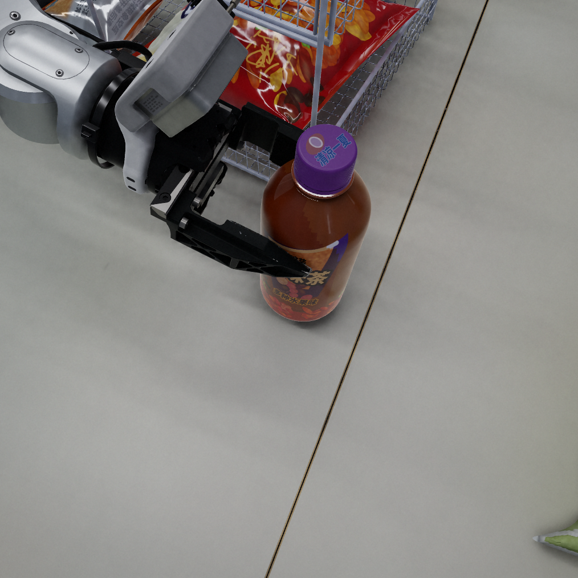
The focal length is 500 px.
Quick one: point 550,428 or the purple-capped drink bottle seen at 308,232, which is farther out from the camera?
Point 550,428 is farther.
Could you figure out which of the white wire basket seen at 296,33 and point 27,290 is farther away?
Point 27,290, I'd say.
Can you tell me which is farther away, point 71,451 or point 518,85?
Point 518,85 is the more distant one.
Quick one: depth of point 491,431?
Looks like 13.7 inches.
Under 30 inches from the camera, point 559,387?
yep
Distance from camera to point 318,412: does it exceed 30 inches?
nope
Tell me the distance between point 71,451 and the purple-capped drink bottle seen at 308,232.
It's about 8.7 inches.
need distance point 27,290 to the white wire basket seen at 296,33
Roughly 10.6 inches in a straight line.
